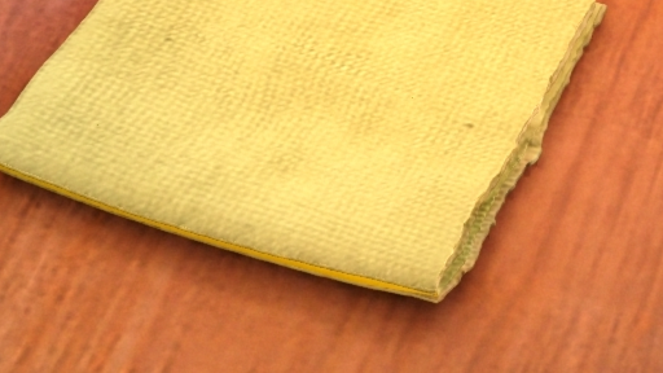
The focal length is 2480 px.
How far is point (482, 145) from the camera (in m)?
0.543
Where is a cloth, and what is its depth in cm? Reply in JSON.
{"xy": [167, 115], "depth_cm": 54.9}
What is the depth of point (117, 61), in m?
0.562
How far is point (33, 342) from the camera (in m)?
0.510
